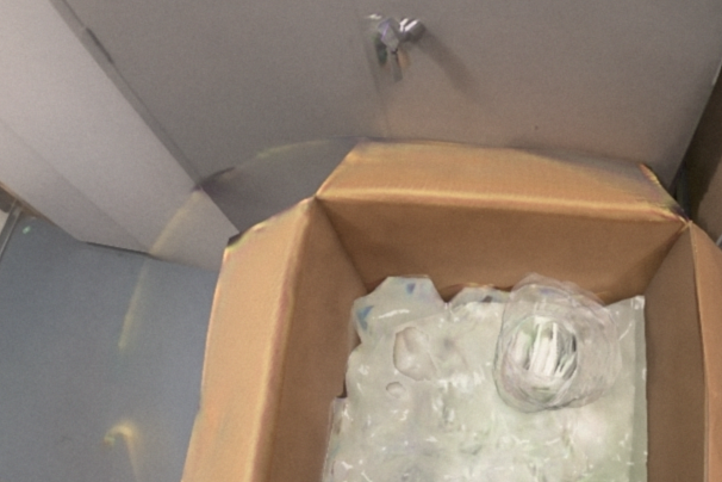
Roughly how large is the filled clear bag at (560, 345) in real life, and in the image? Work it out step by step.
Real size ≈ 14.7 cm
Endpoints: (546, 410), (574, 283)
Size in pixels = √((574 − 546)² + (410 − 283)²) = 130 px
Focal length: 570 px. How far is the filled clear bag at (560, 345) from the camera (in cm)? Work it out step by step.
Distance = focal length × real size ÷ size in pixels = 570 × 14.7 ÷ 130 = 64.5 cm
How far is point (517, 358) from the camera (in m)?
0.662
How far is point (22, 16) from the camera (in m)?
0.699
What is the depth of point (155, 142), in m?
1.005
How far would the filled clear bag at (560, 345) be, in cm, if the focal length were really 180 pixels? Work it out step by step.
Distance = focal length × real size ÷ size in pixels = 180 × 14.7 ÷ 130 = 20.4 cm
